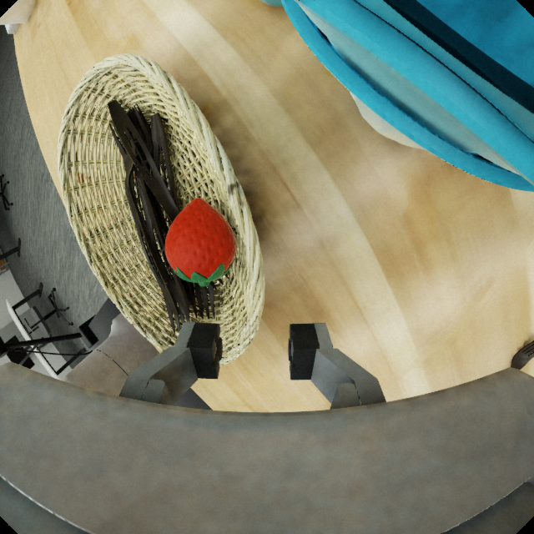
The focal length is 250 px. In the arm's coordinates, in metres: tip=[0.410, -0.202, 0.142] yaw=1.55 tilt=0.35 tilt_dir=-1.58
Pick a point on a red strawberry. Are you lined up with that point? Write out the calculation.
Red strawberry: at (202, 248)
Spot straight below the gripper: (299, 259)
Error right in the image: about -0.043 m
Error up in the image: about 0.021 m
Image right, in the arm's axes = (cos(yaw), sin(yaw)) = (cos(1.55), sin(1.55)) = (0.021, 1.000)
Image up, in the arm's axes = (-sin(yaw), cos(yaw)) = (-1.000, 0.021)
Move = error right * image right + error up * image up = -0.043 * (0.021, 1.000) + 0.021 * (-1.000, 0.021) = (-0.022, -0.043) m
New position = tip + move = (0.410, -0.202) + (-0.022, -0.043) = (0.388, -0.245) m
Length of the move = sqrt((-0.022)^2 + (-0.043)^2) = 0.048 m
Lined up (within 0.02 m)? 0.048 >= 0.02, so no
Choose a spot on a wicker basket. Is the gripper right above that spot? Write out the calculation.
Wicker basket: at (161, 78)
Spot straight below the gripper: (299, 259)
Error right in the image: about -0.058 m
Error up in the image: about 0.115 m
Image right, in the arm's axes = (cos(yaw), sin(yaw)) = (cos(1.55), sin(1.55)) = (0.021, 1.000)
Image up, in the arm's axes = (-sin(yaw), cos(yaw)) = (-1.000, 0.021)
Move = error right * image right + error up * image up = -0.058 * (0.021, 1.000) + 0.115 * (-1.000, 0.021) = (-0.116, -0.056) m
New position = tip + move = (0.410, -0.202) + (-0.116, -0.056) = (0.294, -0.258) m
Length of the move = sqrt((-0.116)^2 + (-0.056)^2) = 0.129 m
Lined up (within 0.02 m)? 0.129 >= 0.02, so no
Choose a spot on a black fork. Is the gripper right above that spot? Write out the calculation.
Black fork: at (146, 206)
Spot straight below the gripper: (299, 259)
Error right in the image: about -0.106 m
Error up in the image: about 0.039 m
Image right, in the arm's axes = (cos(yaw), sin(yaw)) = (cos(1.55), sin(1.55)) = (0.021, 1.000)
Image up, in the arm's axes = (-sin(yaw), cos(yaw)) = (-1.000, 0.021)
Move = error right * image right + error up * image up = -0.106 * (0.021, 1.000) + 0.039 * (-1.000, 0.021) = (-0.041, -0.105) m
New position = tip + move = (0.410, -0.202) + (-0.041, -0.105) = (0.369, -0.307) m
Length of the move = sqrt((-0.041)^2 + (-0.105)^2) = 0.113 m
Lined up (within 0.02 m)? 0.113 >= 0.02, so no
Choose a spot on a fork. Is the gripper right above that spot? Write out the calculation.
Fork: at (162, 282)
Spot straight below the gripper: (299, 259)
Error right in the image: about -0.097 m
Error up in the image: about -0.018 m
Image right, in the arm's axes = (cos(yaw), sin(yaw)) = (cos(1.55), sin(1.55)) = (0.021, 1.000)
Image up, in the arm's axes = (-sin(yaw), cos(yaw)) = (-1.000, 0.021)
Move = error right * image right + error up * image up = -0.097 * (0.021, 1.000) + (-0.018) * (-1.000, 0.021) = (0.016, -0.097) m
New position = tip + move = (0.410, -0.202) + (0.016, -0.097) = (0.426, -0.299) m
Length of the move = sqrt(0.016^2 + (-0.097)^2) = 0.098 m
Lined up (within 0.02 m)? 0.098 >= 0.02, so no
